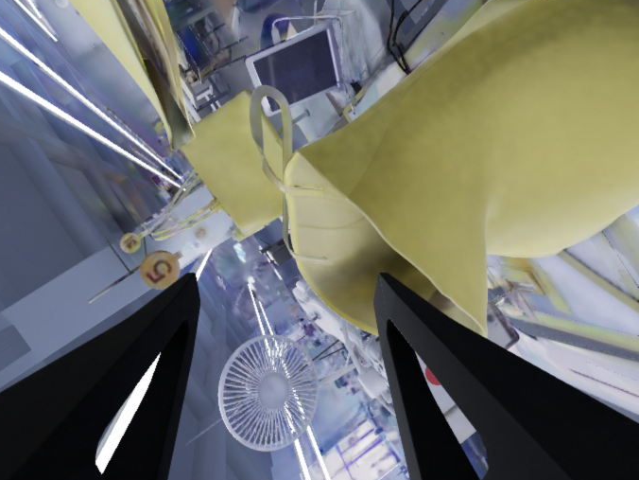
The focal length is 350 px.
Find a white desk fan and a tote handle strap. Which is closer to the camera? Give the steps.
White desk fan: pixel (274, 393), depth ≈ 65.5 cm
Tote handle strap: pixel (284, 109), depth ≈ 53.6 cm
Depths: 53.6 < 65.5
Closer to the camera: tote handle strap
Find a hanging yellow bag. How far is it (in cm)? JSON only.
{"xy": [219, 154], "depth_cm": 113.0}
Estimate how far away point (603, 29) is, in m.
0.22
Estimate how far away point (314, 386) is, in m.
0.71
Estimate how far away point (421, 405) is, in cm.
9.1
